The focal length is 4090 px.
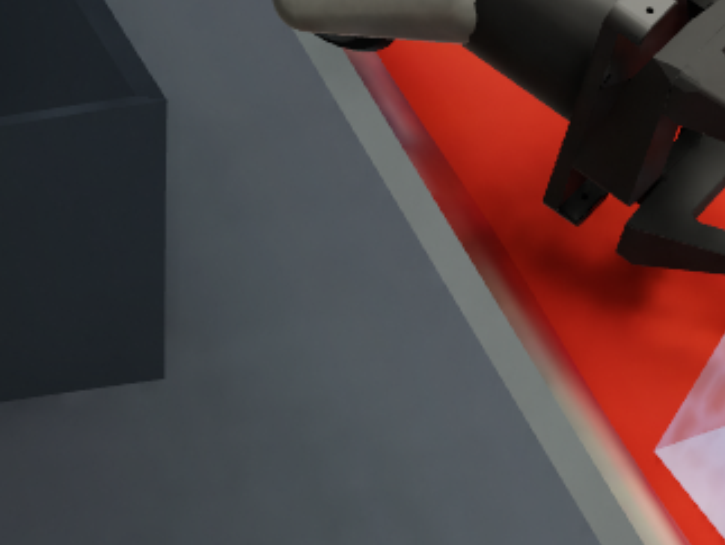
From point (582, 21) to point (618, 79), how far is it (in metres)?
0.021

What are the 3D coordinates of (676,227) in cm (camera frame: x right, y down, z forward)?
(9.7, -1.4, 126.1)

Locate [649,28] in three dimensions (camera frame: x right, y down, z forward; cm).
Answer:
(8.5, -7.2, 120.4)

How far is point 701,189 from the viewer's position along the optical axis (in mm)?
1271

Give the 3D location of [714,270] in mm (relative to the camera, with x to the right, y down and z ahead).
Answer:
(109, -1, 1264)

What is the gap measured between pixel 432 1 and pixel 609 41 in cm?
7.0

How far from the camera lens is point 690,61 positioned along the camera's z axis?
1.203 meters

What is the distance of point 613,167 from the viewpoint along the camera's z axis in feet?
4.095

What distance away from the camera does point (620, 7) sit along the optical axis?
1206 mm

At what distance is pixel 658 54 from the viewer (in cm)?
120.4

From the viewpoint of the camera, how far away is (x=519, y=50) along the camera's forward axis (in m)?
1.250

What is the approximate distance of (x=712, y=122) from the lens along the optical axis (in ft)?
3.967

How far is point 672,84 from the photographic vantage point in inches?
47.39

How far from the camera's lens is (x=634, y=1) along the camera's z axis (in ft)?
3.964
